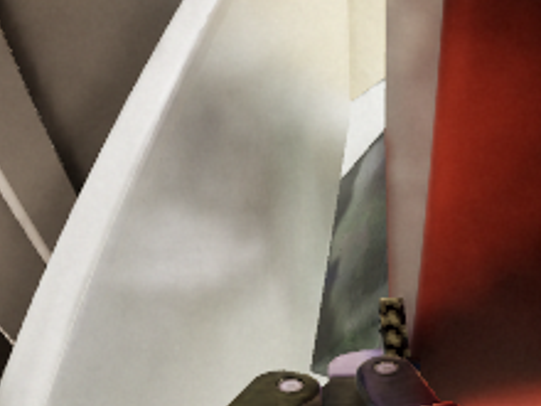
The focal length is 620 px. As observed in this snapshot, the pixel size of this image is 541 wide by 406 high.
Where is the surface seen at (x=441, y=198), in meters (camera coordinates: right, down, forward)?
(0.024, -0.001, 0.086)

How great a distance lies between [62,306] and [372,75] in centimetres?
69.6

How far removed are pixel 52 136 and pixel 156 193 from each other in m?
0.040

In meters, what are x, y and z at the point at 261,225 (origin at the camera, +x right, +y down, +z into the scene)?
(-0.005, 0.013, 0.368)

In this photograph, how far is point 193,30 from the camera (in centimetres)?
23.7

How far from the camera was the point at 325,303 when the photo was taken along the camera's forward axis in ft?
3.271

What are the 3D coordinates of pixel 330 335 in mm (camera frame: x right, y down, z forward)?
(89, 200, 922)

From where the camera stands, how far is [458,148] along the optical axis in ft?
0.255

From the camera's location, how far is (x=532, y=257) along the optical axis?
0.308 feet

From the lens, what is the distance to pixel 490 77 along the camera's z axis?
68mm

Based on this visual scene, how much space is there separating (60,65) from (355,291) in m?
0.755

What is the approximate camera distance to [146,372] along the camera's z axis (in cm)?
20.6

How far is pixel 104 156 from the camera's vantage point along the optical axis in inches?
7.70

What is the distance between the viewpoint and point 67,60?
0.641ft

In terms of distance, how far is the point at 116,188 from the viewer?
186 millimetres

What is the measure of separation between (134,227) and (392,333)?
92 mm
